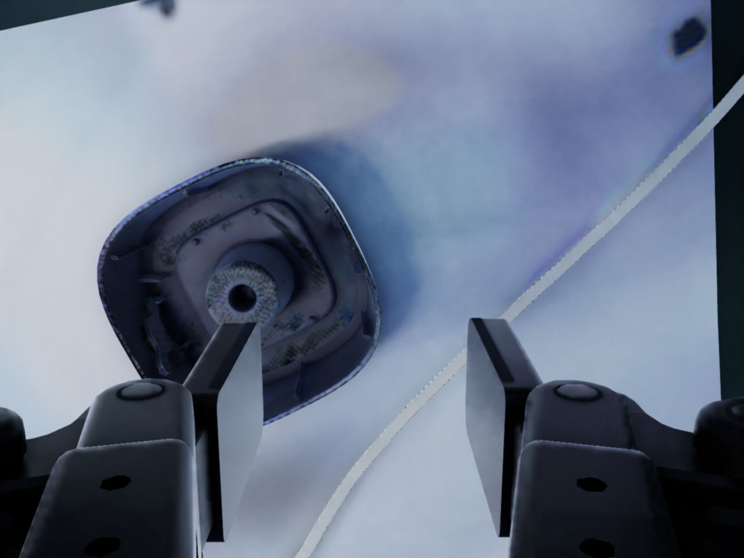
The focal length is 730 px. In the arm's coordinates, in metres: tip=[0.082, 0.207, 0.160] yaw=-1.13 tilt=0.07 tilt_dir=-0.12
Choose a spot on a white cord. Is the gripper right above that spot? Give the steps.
White cord: pixel (696, 139)
Where the gripper would land: (354, 271)
Error right in the image ~ 0.126 m
Error up in the image ~ 0.045 m
Image right, in the arm's axes = (cos(yaw), sin(yaw)) = (cos(-1.13), sin(-1.13)) = (0.427, -0.904)
Image up, in the arm's axes = (-sin(yaw), cos(yaw)) = (0.904, 0.427)
Move = error right * image right + error up * image up = 0.126 * (0.427, -0.904) + 0.045 * (0.904, 0.427) = (0.094, -0.095) m
Goal = tip + move = (0.082, 0.207) + (0.094, -0.095) = (0.176, 0.112) m
Length of the move = sqrt(0.094**2 + (-0.095)**2) = 0.134 m
Lined up (within 0.02 m)? 0.134 >= 0.02, so no
